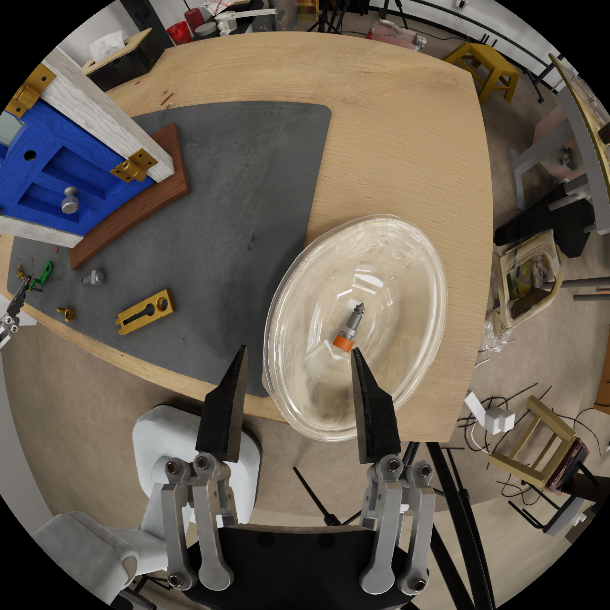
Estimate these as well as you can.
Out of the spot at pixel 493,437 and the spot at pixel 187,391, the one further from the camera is the spot at pixel 493,437.
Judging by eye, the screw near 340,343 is 251 millimetres from the camera.
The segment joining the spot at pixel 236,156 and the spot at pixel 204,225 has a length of 102 millimetres.
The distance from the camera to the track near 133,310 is 275 millimetres.
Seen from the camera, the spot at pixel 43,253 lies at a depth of 298 millimetres.
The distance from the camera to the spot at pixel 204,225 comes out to 279 millimetres.
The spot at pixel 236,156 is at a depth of 277 millimetres.
